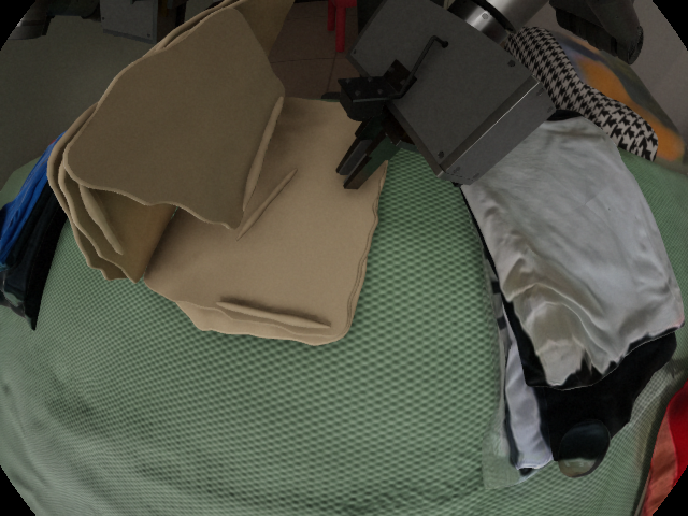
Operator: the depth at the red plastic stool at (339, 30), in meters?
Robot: 0.950
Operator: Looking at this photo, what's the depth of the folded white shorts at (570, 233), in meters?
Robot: 0.173
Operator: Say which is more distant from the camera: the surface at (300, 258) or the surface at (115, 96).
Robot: surface at (300, 258)
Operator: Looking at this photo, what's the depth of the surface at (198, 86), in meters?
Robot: 0.111
